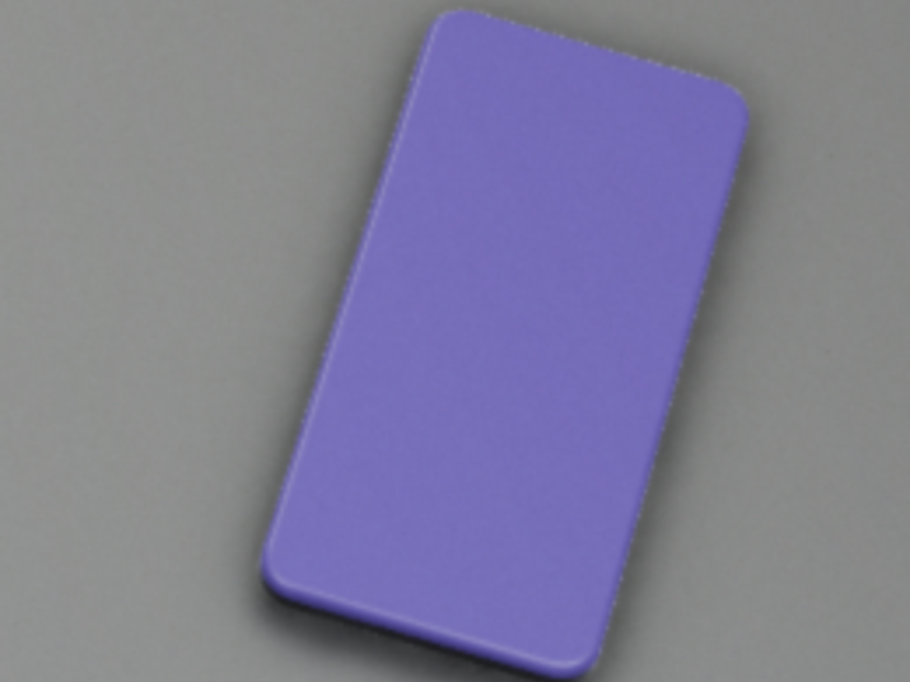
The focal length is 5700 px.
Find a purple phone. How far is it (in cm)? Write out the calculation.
Location: (446, 463)
Opposite edges: (343, 297), (671, 395)
Apparent span = sqrt((671 - 343)^2 + (395 - 297)^2) = 342 px
True span ≈ 7.3 cm
Depth = focal length * true span / apparent span = 5700 * 7.3 / 342 = 121.7 cm
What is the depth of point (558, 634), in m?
1.196
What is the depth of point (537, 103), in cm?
125.9
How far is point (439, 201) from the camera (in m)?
1.246
